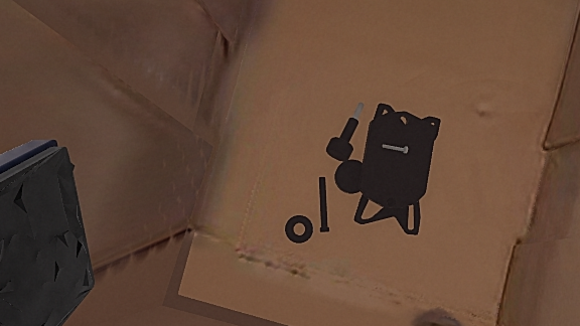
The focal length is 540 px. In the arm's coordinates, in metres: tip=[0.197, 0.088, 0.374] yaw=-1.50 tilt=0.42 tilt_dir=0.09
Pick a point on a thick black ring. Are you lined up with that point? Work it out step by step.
Thick black ring: at (306, 235)
Going straight down, the gripper lands at: (339, 228)
Offset right in the image ≈ -0.027 m
Offset up in the image ≈ -0.006 m
Image right, in the arm's axes = (cos(yaw), sin(yaw)) = (cos(-1.50), sin(-1.50)) = (0.071, -0.997)
Image up, in the arm's axes = (-sin(yaw), cos(yaw)) = (0.997, 0.071)
Move = offset right × image right + offset up × image up = -0.027 × (0.071, -0.997) + (-0.006) × (0.997, 0.071) = (-0.008, 0.026) m
Target = tip + move = (0.197, 0.088) + (-0.008, 0.026) = (0.189, 0.114) m
Length of the move = √((-0.008)² + 0.026²) = 0.027 m
Lined up (within 0.02 m)? 0.027 ≥ 0.02, so no
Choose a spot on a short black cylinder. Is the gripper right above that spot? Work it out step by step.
Short black cylinder: at (349, 180)
Going straight down, the gripper lands at: (339, 228)
Offset right in the image ≈ 0.010 m
Offset up in the image ≈ 0.038 m
Image right, in the arm's axes = (cos(yaw), sin(yaw)) = (cos(-1.50), sin(-1.50)) = (0.071, -0.997)
Image up, in the arm's axes = (-sin(yaw), cos(yaw)) = (0.997, 0.071)
Move = offset right × image right + offset up × image up = 0.010 × (0.071, -0.997) + 0.038 × (0.997, 0.071) = (0.039, -0.007) m
Target = tip + move = (0.197, 0.088) + (0.039, -0.007) = (0.236, 0.081) m
Length of the move = √(0.039² + (-0.007)²) = 0.040 m
Lined up (within 0.02 m)? 0.040 ≥ 0.02, so no
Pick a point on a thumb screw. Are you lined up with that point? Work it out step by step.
Thumb screw: at (341, 144)
Going straight down, the gripper lands at: (339, 228)
Offset right in the image ≈ 0.004 m
Offset up in the image ≈ 0.066 m
Image right, in the arm's axes = (cos(yaw), sin(yaw)) = (cos(-1.50), sin(-1.50)) = (0.071, -0.997)
Image up, in the arm's axes = (-sin(yaw), cos(yaw)) = (0.997, 0.071)
Move = offset right × image right + offset up × image up = 0.004 × (0.071, -0.997) + 0.066 × (0.997, 0.071) = (0.066, 0.001) m
Target = tip + move = (0.197, 0.088) + (0.066, 0.001) = (0.263, 0.089) m
Length of the move = √(0.066² + 0.001²) = 0.066 m
Lined up (within 0.02 m)? 0.066 ≥ 0.02, so no
